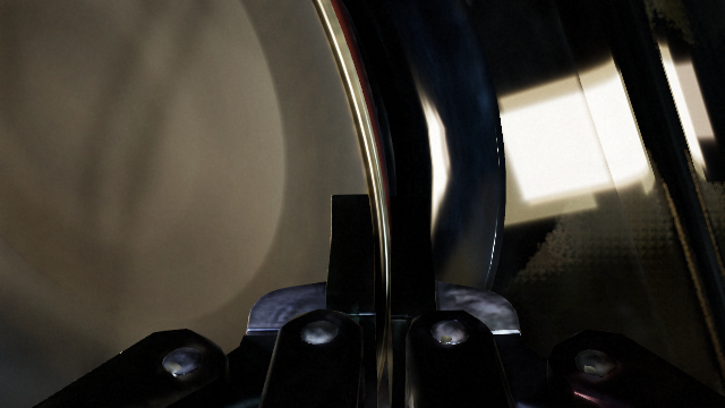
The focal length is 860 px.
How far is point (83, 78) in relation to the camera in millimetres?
208

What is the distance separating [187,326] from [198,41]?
0.266 feet

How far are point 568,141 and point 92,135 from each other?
0.383ft

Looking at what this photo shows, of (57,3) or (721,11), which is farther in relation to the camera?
(57,3)

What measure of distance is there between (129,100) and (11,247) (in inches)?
3.09

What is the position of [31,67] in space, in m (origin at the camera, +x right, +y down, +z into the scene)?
(-0.083, -0.034, 0.216)

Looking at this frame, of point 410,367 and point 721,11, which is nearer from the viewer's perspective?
point 410,367

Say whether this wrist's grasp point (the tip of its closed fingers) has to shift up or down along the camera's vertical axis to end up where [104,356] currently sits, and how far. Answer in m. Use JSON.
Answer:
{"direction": "down", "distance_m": 0.037}

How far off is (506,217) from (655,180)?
34 mm

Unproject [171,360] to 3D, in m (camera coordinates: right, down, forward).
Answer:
(-0.025, 0.020, 0.111)

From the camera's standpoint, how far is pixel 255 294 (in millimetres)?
211

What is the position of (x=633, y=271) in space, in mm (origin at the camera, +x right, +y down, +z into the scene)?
(57, 14, 180)

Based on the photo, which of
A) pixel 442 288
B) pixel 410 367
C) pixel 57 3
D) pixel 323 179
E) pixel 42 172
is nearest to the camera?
pixel 410 367

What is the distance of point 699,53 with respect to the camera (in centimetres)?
15.0

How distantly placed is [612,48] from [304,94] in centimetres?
6.1

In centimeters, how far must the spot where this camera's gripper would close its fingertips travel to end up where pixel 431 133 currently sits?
3.6

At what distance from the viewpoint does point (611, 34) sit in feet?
0.539

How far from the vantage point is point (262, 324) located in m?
0.126

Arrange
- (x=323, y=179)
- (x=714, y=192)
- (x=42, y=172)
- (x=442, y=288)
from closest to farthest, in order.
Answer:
(x=442, y=288)
(x=714, y=192)
(x=323, y=179)
(x=42, y=172)

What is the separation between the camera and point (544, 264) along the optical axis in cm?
19.0

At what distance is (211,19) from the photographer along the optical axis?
0.597 feet

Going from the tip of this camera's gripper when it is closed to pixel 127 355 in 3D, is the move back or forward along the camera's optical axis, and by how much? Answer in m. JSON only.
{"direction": "back", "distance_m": 0.049}

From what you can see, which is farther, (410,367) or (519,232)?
(519,232)

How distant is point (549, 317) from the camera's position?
0.194 metres

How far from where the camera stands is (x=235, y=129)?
19.2 centimetres

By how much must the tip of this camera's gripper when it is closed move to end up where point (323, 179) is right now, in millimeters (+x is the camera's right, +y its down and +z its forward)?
(-11, -12, 20)

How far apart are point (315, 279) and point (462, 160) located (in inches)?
1.66
